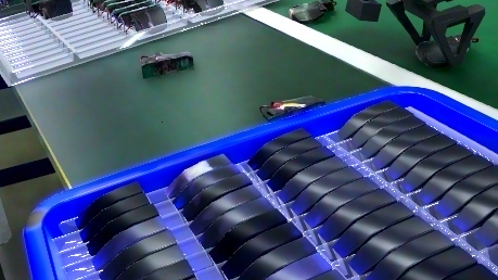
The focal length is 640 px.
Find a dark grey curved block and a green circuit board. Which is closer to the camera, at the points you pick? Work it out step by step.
Dark grey curved block: pixel (193, 172), depth ~ 60.7 cm
Green circuit board: pixel (149, 13), depth ~ 107.8 cm
Depths: 60.7 < 107.8
Closer: dark grey curved block
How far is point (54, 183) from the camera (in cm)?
207.8
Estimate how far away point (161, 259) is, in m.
0.495
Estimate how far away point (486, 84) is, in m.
0.766
